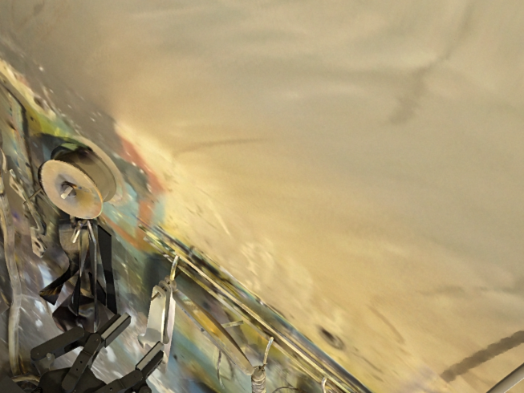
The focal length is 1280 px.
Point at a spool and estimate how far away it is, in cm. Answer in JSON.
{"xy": [94, 184], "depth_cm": 122.0}
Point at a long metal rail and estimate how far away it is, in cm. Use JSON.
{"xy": [295, 346], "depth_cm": 117.1}
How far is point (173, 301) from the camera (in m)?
1.276
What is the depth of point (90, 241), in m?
1.347
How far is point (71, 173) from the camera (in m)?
1.226
